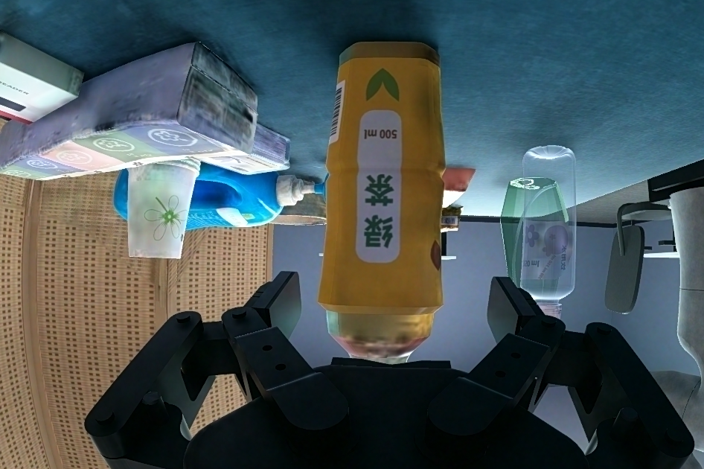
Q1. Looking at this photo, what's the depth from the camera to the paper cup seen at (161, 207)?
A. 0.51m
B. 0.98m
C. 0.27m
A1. C

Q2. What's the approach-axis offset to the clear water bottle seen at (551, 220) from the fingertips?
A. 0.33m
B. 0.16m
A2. B

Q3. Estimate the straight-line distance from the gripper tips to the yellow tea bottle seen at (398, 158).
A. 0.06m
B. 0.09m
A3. A

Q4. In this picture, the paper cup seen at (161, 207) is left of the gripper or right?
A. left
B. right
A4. A

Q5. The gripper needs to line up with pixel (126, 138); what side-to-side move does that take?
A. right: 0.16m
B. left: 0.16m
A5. B

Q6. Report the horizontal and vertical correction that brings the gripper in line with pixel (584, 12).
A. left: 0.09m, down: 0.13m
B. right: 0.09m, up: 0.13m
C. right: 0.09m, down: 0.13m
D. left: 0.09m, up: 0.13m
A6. B

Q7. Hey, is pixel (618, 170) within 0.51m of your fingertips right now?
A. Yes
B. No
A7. A

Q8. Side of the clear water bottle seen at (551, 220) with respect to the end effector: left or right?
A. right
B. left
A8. A

